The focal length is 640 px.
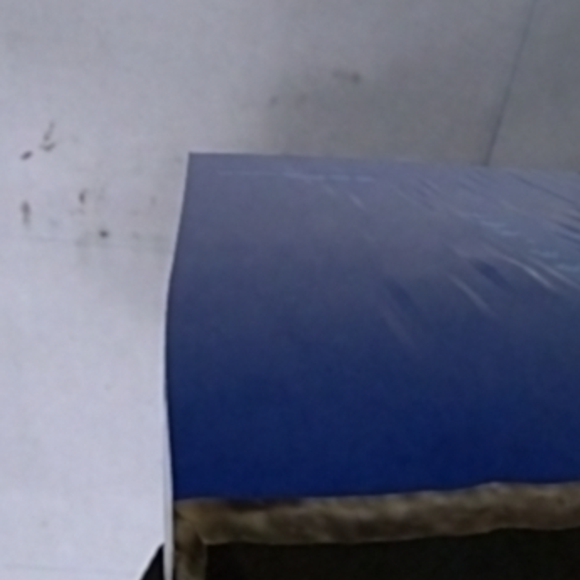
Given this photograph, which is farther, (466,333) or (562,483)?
(466,333)

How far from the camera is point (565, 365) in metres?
0.077

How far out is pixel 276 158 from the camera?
0.199 meters

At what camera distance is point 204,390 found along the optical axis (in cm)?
6.7

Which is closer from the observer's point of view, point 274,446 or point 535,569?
point 274,446

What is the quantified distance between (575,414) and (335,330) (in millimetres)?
28

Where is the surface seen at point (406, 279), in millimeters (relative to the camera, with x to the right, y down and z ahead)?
(17, -1, 101)

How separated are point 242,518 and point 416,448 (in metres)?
0.017

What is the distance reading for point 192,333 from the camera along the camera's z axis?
0.266 feet

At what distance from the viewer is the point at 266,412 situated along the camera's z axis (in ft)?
0.209

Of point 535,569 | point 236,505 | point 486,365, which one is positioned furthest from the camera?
point 535,569

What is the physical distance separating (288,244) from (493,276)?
3.6cm

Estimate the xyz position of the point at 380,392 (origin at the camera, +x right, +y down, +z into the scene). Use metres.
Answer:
(0.009, 0.011, 0.068)

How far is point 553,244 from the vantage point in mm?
129

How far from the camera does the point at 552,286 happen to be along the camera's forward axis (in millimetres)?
101

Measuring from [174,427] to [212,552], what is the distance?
41 mm

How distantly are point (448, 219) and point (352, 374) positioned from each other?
8.0 cm

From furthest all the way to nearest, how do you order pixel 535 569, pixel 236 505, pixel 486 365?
pixel 535 569 > pixel 486 365 > pixel 236 505

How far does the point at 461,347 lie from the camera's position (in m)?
0.079

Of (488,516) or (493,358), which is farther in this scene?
(493,358)

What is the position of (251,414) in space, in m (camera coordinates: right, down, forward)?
(-0.004, 0.012, 0.063)

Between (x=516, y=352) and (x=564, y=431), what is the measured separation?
0.016 meters

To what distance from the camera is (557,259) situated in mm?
118
